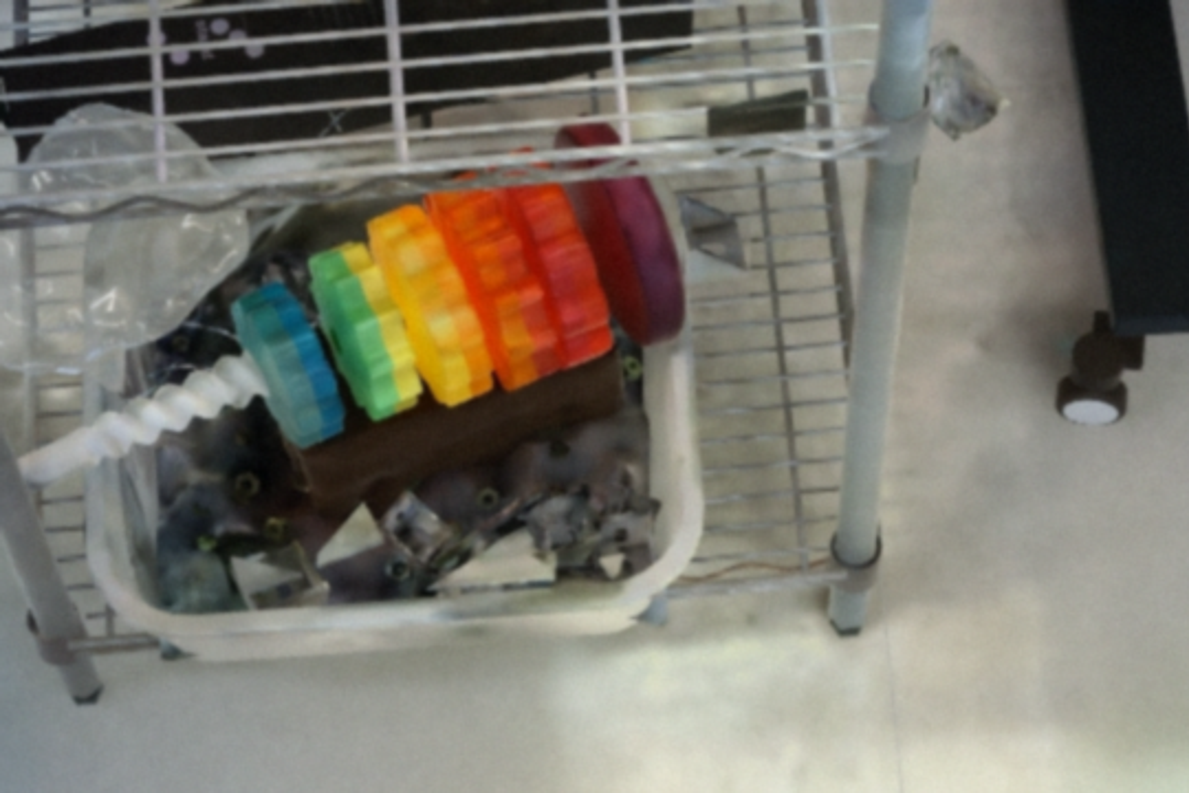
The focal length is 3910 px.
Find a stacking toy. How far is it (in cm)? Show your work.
Location: (549, 272)
Edge pixels: (324, 332), (672, 235)
Span in pixels = sqrt((672 - 324)**2 + (332 - 235)**2) = 361 px
Real span ~ 21.4 cm
Distance from the camera = focal length * real span / span in pixels = 3910 * 21.4 / 361 = 231.8 cm
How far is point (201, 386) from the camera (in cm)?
230.0
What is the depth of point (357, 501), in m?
2.443
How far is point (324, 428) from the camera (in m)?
2.309
